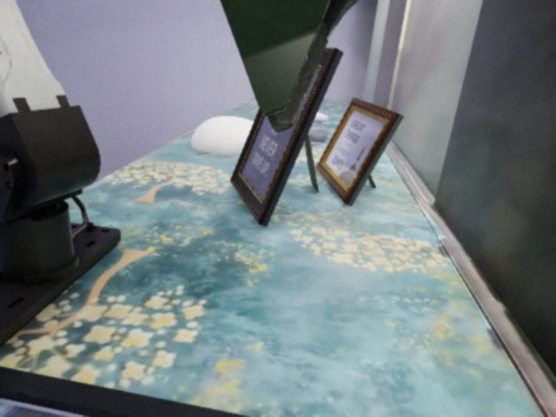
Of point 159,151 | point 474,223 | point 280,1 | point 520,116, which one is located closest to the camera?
point 280,1

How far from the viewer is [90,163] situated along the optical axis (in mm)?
350

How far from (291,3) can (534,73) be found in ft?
1.137

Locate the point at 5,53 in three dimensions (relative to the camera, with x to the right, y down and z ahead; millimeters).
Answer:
(-202, -115, 304)

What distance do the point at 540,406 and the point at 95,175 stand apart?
39.5 centimetres

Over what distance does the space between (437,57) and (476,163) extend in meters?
0.402

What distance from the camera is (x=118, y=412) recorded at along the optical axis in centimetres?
22.6

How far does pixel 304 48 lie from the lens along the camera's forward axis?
184 mm

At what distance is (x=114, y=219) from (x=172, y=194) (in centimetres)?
12.3

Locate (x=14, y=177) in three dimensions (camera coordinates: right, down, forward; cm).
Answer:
(-19.2, -2.3, 29.9)

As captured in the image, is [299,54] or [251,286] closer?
[299,54]

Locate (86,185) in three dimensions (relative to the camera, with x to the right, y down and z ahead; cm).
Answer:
(-17.0, -2.1, 36.4)

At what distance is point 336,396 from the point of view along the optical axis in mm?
287

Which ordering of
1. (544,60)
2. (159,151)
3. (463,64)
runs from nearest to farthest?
1. (544,60)
2. (463,64)
3. (159,151)

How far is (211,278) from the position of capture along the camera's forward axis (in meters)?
0.420

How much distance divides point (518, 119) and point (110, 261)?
1.499 feet

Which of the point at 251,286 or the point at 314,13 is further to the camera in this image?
the point at 251,286

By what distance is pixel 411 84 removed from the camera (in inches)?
41.88

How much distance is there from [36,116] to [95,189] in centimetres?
34.2

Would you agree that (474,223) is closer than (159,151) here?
Yes

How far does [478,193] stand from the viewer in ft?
1.684

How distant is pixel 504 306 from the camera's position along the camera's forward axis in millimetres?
411

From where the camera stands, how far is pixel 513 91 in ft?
1.488
